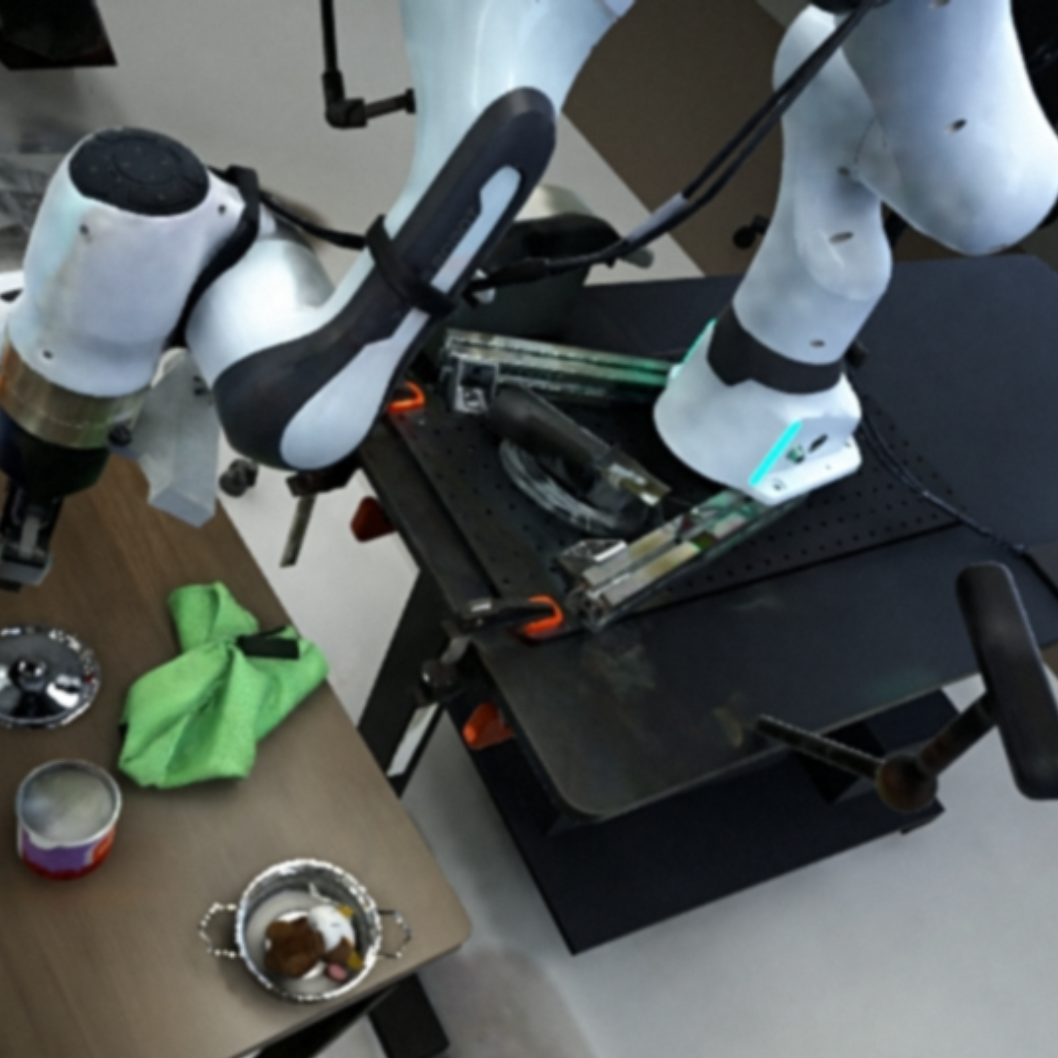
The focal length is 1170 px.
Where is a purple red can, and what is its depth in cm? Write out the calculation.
Position in the image: (60, 863)
Opposite edges: (18, 850), (108, 854)
Size in the image = sqrt((108 - 18)^2 + (854 - 850)^2) = 90 px
Real size ≈ 5.8 cm
Depth = focal length * real size / size in the image = 1170 * 5.8 / 90 = 75.4 cm
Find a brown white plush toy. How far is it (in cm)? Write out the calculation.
Position in the image: (324, 928)
Opposite edges: (266, 927), (354, 935)
Size in the image = sqrt((354 - 266)^2 + (935 - 927)^2) = 88 px
Real size ≈ 6.3 cm
Depth = focal length * real size / size in the image = 1170 * 6.3 / 88 = 83.8 cm
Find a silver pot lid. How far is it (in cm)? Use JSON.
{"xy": [0, 680], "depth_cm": 88.3}
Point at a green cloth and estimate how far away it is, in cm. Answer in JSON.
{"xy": [215, 737], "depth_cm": 86.5}
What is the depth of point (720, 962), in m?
1.766
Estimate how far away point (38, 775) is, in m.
0.793
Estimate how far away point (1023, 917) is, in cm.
200.9
